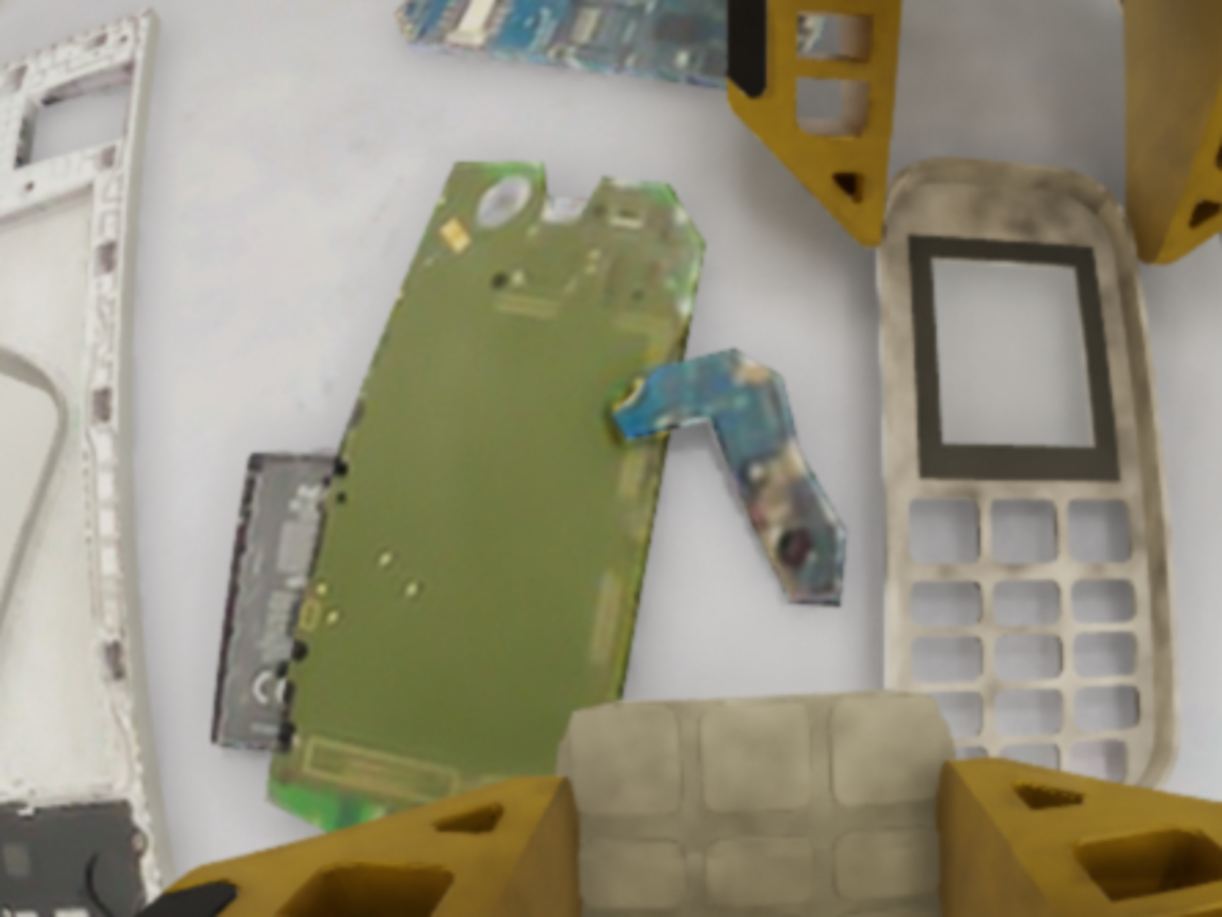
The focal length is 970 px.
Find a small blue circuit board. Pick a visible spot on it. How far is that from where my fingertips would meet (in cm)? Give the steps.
Where the fingertips would meet: at (757, 813), depth: about 8.9 cm
Small blue circuit board: at (756, 402), depth: about 16.2 cm
Ahead = object depth - fingertip depth = 16.2 - 8.9 = 7.3 cm
Right of the fingertips: about 0.3 cm
Down from the fingertips: about -3.9 cm
Total distance = sqrt(ahead^2 + right^2 + down^2) = sqrt(7.3^2 + 0.3^2 + (-3.9)^2) = 8.3 cm
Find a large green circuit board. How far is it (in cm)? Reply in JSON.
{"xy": [539, 308], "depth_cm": 16.7}
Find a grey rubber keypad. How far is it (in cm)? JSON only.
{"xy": [789, 888], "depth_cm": 8.7}
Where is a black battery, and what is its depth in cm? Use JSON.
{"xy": [259, 668], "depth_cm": 14.6}
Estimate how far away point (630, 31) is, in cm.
19.0
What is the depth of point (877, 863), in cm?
8.7
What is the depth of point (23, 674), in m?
0.144
